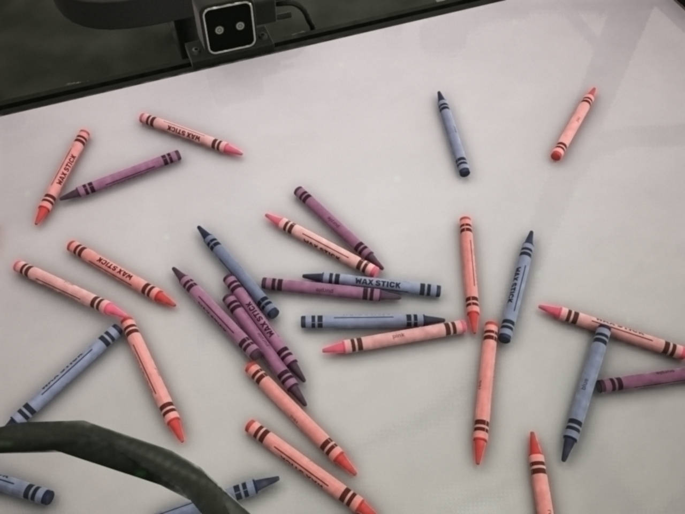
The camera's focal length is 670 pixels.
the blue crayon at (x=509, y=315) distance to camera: 17.0 inches
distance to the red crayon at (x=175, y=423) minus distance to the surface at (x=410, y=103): -6.7 inches
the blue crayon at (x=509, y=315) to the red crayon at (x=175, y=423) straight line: 8.5 inches
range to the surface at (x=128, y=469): 4.2 inches
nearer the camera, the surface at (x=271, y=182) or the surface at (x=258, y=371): the surface at (x=258, y=371)
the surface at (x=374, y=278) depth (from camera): 17.6 inches
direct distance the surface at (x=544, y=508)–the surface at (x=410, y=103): 13.1 inches
